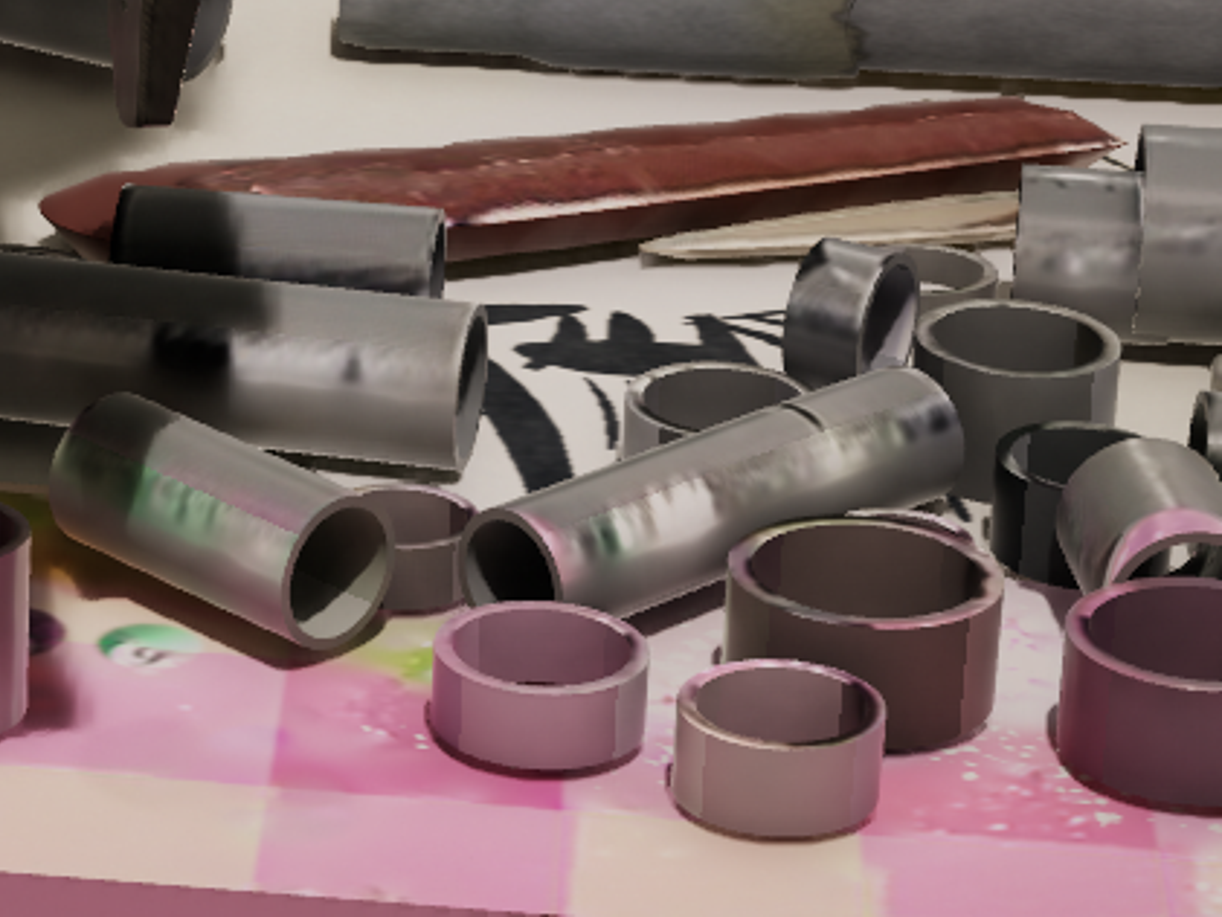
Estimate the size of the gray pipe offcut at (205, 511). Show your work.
Actual size: about 4.9 cm
Opposite edges: (60, 444), (385, 594)
Size in the image = sqrt((385 - 60)^2 + (594 - 444)^2) = 358 px
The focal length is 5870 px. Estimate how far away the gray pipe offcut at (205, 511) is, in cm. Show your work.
Distance = focal length * actual size / size in the image = 5870 * 4.9 / 358 = 80.3 cm
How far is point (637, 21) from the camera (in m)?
0.977
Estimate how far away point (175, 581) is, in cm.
78.1
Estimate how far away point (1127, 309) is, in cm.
87.0
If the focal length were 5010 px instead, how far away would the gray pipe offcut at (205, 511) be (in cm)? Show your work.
Distance = focal length * actual size / size in the image = 5010 * 4.9 / 358 = 68.6 cm
